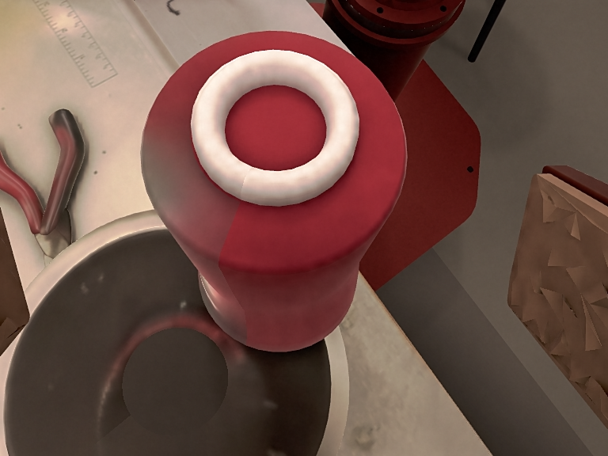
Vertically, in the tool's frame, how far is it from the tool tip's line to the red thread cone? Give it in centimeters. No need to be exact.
up by 2 centimetres
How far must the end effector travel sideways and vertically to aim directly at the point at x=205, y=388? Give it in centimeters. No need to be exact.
left by 3 centimetres, down by 9 centimetres
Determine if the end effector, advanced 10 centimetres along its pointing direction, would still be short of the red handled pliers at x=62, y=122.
yes
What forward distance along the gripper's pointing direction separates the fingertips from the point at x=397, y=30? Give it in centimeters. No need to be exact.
about 41 centimetres
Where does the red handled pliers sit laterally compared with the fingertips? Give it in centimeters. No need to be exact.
left by 14 centimetres
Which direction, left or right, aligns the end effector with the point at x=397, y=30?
right
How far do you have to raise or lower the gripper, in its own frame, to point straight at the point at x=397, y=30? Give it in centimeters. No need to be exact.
up by 2 centimetres
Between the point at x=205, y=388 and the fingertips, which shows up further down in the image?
the point at x=205, y=388
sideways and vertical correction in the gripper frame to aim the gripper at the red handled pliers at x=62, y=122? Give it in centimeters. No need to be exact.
left by 14 centimetres, down by 3 centimetres
